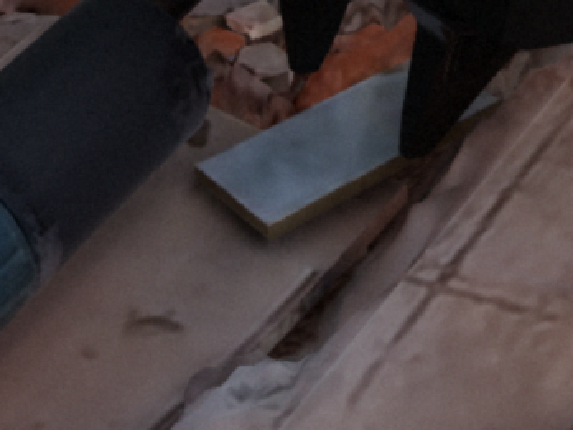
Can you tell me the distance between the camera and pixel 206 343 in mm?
692

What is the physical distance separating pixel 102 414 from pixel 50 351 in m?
0.033

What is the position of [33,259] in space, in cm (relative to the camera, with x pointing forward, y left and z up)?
(67.3, 7.7, -1.4)

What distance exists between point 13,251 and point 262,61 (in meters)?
0.184

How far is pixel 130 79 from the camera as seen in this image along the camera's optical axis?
0.706 meters

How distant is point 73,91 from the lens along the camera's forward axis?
694mm

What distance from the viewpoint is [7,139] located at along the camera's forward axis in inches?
26.61

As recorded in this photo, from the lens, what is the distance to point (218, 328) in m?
0.697

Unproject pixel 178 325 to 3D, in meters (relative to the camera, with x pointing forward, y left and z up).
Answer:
(0.699, 0.034, -0.035)

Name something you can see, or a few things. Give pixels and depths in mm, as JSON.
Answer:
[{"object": "small blue-grey tile strip", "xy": [280, 178], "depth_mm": 733}]

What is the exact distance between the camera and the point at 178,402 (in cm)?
67.2

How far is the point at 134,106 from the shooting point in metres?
0.704

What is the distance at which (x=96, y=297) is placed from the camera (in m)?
0.709

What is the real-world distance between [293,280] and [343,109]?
0.078 m
